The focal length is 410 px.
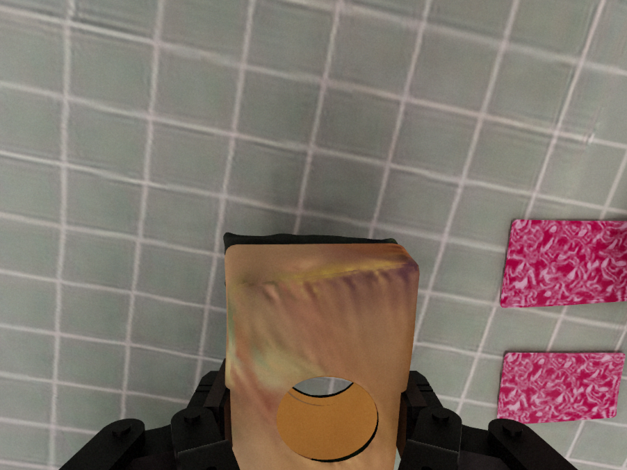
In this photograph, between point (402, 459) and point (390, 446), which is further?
point (390, 446)

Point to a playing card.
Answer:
(543, 269)

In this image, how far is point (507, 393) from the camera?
0.962 ft

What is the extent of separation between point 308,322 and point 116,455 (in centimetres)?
6.1

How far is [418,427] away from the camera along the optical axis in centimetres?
11.5

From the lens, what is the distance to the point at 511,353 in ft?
0.93

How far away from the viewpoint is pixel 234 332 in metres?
0.13

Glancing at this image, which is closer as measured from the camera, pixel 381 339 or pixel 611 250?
pixel 381 339

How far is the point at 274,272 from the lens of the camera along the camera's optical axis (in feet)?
0.43

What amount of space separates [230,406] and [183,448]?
32 mm

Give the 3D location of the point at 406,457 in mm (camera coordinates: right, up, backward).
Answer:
(22, -52, -96)

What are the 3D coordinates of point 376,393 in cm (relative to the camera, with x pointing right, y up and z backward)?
(2.1, -5.2, -13.5)

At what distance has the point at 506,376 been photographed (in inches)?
11.38

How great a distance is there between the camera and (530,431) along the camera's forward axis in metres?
0.11

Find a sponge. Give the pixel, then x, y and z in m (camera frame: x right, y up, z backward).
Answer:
(285, 284), at (-0.009, -0.016, -0.125)

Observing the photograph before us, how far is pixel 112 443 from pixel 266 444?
5.3 cm

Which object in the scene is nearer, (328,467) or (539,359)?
(328,467)

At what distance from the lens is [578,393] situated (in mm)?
295

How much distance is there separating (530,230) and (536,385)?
117mm
